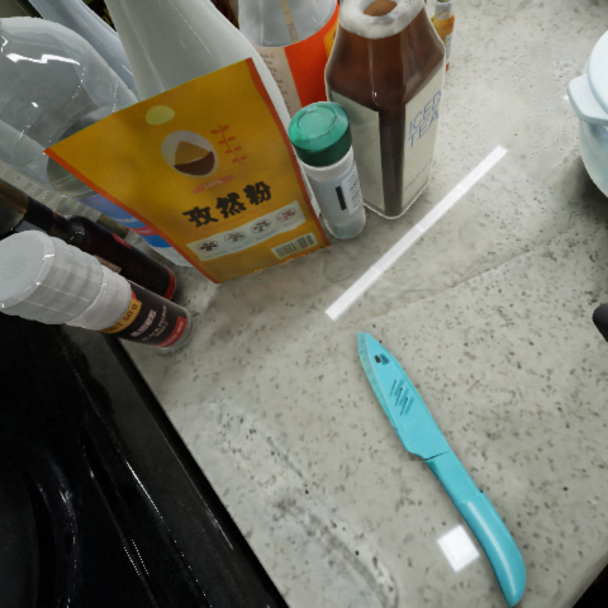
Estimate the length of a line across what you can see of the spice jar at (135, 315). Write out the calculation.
Physical size ≈ 4.2 cm
Edge pixels: (123, 339), (148, 290)
Apparent size = √((148 - 123)² + (339 - 290)²) = 55 px
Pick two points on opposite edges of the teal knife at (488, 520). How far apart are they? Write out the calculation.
Physical size ≈ 2.1 cm
Edge pixels: (471, 531), (498, 515)
Apparent size = √((498 - 471)² + (531 - 515)²) = 31 px
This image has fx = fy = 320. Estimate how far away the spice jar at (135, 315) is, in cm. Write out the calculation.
Distance = focal length × physical size / apparent size = 320 × 4.2 / 55 = 24.4 cm
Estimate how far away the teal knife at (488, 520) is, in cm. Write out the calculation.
Distance = focal length × physical size / apparent size = 320 × 2.1 / 31 = 21.7 cm
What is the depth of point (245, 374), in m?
0.281
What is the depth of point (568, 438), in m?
0.227
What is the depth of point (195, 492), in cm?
24.0
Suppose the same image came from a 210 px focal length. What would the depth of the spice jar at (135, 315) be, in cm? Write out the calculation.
Distance = focal length × physical size / apparent size = 210 × 4.2 / 55 = 16.0 cm
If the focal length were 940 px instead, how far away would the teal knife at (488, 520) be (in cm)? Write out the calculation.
Distance = focal length × physical size / apparent size = 940 × 2.1 / 31 = 63.7 cm
